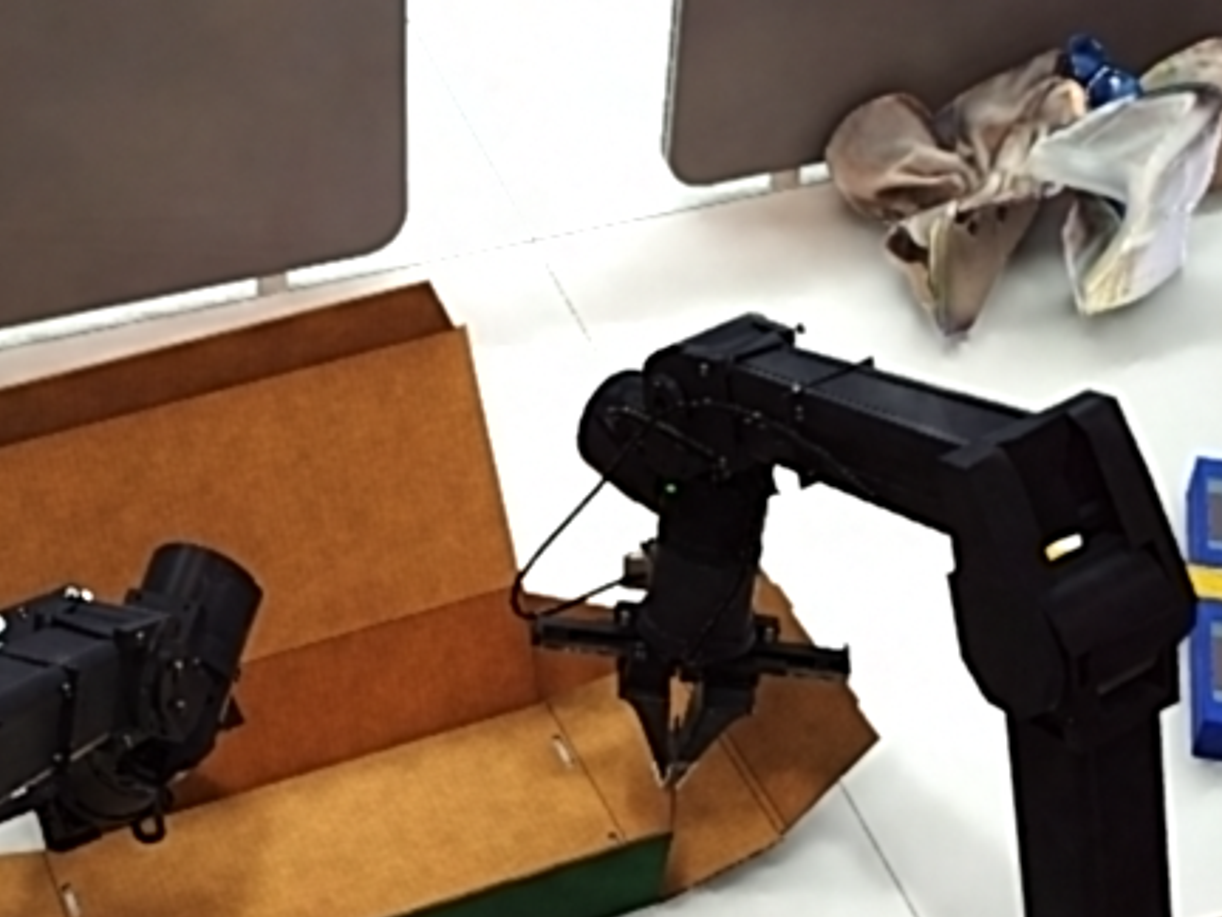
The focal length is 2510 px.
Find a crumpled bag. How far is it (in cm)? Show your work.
Pixel: (883, 157)
Edges: (885, 238), (1083, 100)
Size in pixels = sqrt((1083 - 885)**2 + (238 - 100)**2) = 241 px
Real size ~ 16.4 cm
Distance = focal length * real size / size in pixels = 2510 * 16.4 / 241 = 170.8 cm
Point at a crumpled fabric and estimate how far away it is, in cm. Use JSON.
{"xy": [1118, 185], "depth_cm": 169.9}
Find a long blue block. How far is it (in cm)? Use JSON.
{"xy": [1217, 677], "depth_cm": 147.7}
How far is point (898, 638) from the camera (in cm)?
155.4
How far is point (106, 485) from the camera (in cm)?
141.5
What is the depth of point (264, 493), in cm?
144.0
